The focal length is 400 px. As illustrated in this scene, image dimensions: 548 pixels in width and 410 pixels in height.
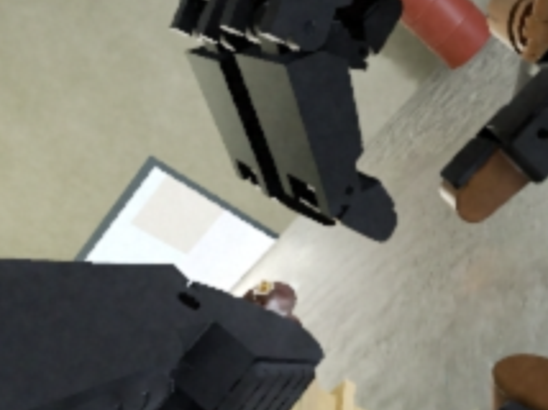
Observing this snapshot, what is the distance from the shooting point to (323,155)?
116 mm

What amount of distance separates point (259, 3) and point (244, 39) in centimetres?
1.5

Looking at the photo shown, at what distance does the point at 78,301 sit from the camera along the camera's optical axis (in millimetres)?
58

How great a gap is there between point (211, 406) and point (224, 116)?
0.093 m

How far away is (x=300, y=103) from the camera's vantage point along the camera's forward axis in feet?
0.345

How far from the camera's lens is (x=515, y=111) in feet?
0.431

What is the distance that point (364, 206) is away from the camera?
13.5cm

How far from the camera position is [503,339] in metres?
1.298

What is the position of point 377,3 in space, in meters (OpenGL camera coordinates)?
(0.048, 0.096, -0.173)

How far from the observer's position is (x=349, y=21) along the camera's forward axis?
7.23 inches

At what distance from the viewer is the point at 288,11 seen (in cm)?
9.3

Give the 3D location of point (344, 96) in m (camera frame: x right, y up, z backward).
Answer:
(0.021, 0.032, -0.111)

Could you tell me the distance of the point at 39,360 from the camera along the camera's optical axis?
0.155 ft

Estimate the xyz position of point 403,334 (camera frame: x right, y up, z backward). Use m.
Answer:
(0.620, -0.580, -1.871)
